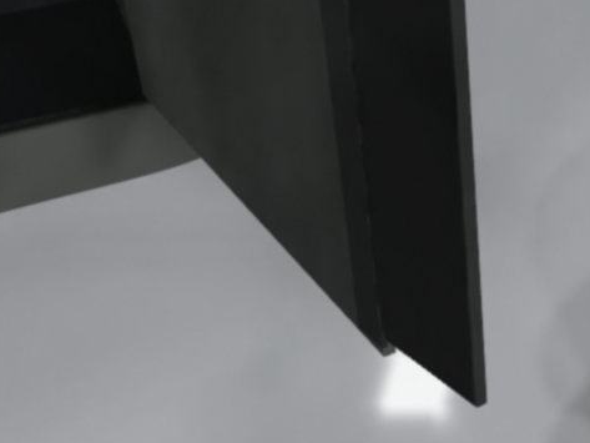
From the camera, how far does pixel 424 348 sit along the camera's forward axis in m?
0.152

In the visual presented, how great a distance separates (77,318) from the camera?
0.904 ft

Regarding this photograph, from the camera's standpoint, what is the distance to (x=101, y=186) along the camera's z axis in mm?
257

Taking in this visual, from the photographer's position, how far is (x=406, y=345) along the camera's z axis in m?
0.156

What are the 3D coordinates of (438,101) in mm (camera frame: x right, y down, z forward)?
(16, -13, 126)

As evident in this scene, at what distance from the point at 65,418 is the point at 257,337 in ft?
0.166

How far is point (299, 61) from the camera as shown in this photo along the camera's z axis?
15.6cm

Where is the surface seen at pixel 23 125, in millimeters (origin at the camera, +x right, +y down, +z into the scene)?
(-58, -21, 249)

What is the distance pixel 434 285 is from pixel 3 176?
13.5 centimetres

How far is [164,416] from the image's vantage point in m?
0.296

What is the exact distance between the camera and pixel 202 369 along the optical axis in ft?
0.959

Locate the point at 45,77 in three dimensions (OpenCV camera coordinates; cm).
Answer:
(-5.7, -3.3, 26.7)

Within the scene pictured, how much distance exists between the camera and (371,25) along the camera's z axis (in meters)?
0.133

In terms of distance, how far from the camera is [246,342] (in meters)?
0.292

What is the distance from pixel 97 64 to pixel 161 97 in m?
0.042

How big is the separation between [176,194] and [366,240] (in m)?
0.119
